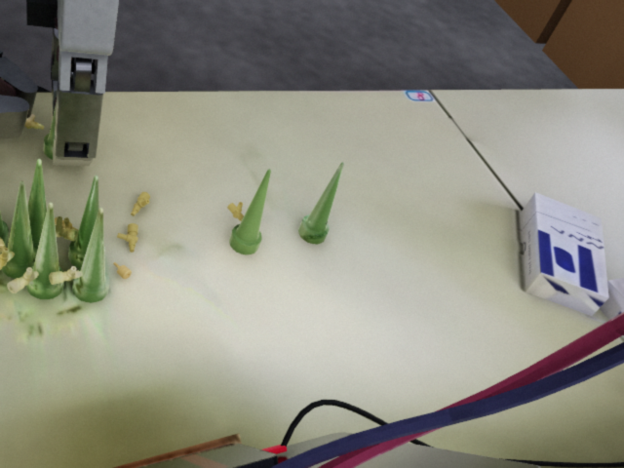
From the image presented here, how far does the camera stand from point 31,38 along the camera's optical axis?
80.73 inches

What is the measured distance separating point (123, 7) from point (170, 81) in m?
0.385

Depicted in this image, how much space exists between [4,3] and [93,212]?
5.940ft

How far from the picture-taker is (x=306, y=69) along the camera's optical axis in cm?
236.9

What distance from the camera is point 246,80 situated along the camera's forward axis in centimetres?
222.4

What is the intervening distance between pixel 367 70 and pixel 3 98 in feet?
6.309

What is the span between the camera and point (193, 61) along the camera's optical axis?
2.208 m

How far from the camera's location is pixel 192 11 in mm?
2406

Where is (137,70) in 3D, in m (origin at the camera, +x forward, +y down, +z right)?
(2.095, -0.473, -0.504)

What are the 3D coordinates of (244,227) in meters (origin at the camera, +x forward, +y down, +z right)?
(0.692, -0.006, -0.065)

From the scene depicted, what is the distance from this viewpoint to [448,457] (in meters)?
0.407

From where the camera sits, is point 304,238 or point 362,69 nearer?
point 304,238

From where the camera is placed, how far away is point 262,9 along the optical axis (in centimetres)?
255.4

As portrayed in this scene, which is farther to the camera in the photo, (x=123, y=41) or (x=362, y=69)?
(x=362, y=69)

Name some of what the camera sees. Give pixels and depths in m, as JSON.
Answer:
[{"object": "black cable", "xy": [368, 416], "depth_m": 0.531}, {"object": "white box", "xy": [563, 227], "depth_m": 0.839}, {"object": "green cone", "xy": [93, 271], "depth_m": 0.597}]

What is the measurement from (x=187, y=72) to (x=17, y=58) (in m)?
0.472

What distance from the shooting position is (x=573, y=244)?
0.824 meters

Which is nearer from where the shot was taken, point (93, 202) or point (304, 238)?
point (93, 202)
